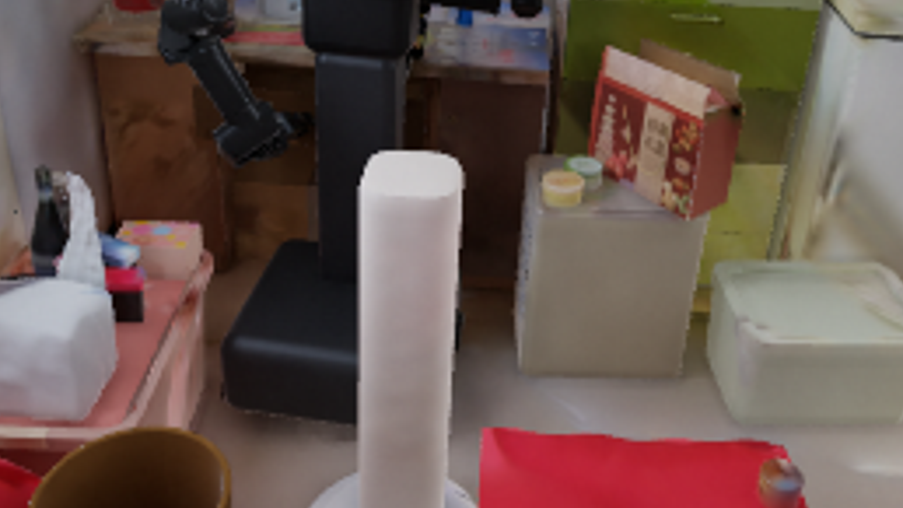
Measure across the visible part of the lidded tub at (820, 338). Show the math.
Physical span: about 39.3 cm
Edge pixels: (824, 263), (824, 423)
Apparent span = 423 - 263 = 160 px
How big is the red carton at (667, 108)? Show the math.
Physical span: about 35.2 cm
Edge pixels: (650, 199), (679, 52)
Apparent span = sqrt((679 - 650)^2 + (199 - 52)^2) = 150 px
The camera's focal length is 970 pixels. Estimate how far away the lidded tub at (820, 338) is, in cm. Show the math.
Distance = focal length * physical span / apparent span = 970 * 39.3 / 160 = 238.3 cm
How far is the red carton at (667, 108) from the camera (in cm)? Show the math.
Distance = focal length * physical span / apparent span = 970 * 35.2 / 150 = 227.6 cm
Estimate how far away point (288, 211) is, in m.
2.703
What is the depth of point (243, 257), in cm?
277.3
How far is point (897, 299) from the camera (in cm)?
237.8
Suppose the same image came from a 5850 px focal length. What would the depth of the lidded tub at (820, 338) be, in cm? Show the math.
Distance = focal length * physical span / apparent span = 5850 * 39.3 / 160 = 1436.9 cm
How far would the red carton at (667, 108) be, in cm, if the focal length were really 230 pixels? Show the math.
Distance = focal length * physical span / apparent span = 230 * 35.2 / 150 = 54.0 cm
